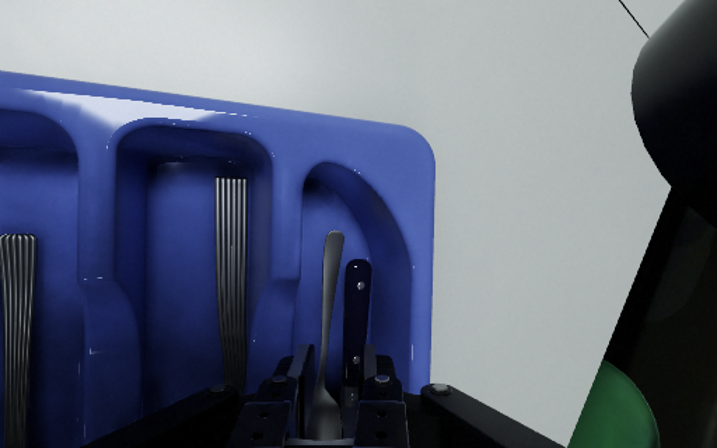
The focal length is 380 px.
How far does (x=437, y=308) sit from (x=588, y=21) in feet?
0.80

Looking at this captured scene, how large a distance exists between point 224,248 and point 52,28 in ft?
0.39

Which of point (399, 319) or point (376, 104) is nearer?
point (399, 319)

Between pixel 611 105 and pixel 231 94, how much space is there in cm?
28.3

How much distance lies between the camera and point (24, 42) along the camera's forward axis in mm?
161

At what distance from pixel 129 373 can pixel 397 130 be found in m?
0.16

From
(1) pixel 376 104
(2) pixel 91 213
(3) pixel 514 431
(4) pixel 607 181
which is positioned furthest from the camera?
(4) pixel 607 181

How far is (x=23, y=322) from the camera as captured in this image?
6.17 inches

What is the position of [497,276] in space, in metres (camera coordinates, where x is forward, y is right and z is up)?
(0.259, 0.094, -0.035)

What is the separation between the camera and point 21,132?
143 millimetres

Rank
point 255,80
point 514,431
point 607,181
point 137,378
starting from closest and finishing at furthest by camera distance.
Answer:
point 514,431 < point 137,378 < point 255,80 < point 607,181

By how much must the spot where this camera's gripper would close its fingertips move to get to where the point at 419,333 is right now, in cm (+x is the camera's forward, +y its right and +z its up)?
(1.3, 3.8, 1.1)

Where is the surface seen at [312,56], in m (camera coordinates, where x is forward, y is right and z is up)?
(0.208, -0.025, 0.090)

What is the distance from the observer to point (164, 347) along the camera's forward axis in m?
0.18

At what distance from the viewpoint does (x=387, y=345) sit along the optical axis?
201 millimetres

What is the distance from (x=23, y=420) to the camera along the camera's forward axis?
153mm

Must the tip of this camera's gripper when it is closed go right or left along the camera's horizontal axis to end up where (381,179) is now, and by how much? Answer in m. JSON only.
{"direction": "right", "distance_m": 0.020}

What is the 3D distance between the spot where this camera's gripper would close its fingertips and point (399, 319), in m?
0.04

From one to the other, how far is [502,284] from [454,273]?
0.132 feet

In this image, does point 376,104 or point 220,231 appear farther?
point 376,104

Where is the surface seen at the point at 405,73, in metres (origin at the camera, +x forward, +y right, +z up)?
(0.230, 0.028, 0.090)

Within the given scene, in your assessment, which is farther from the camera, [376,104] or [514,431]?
[376,104]

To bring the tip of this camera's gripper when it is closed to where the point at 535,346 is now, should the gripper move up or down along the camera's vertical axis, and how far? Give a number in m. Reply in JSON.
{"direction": "down", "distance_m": 0.024}

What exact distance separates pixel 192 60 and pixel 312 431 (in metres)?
0.20

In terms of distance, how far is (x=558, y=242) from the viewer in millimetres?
280

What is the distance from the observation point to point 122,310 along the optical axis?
6.15 inches

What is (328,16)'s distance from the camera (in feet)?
0.69
